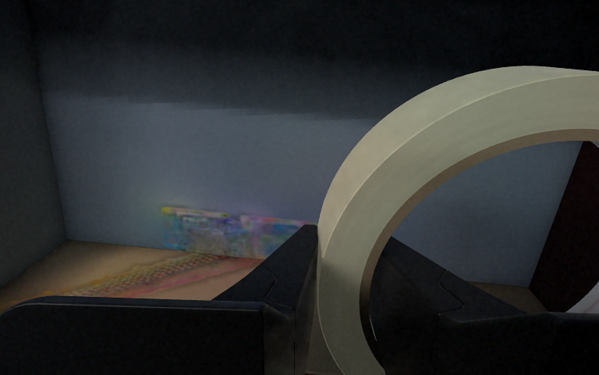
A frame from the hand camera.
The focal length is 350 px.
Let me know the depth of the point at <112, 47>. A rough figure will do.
10 inches
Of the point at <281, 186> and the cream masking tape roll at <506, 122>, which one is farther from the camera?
the point at <281, 186>
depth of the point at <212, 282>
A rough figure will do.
10 inches
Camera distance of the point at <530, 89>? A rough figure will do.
3 inches
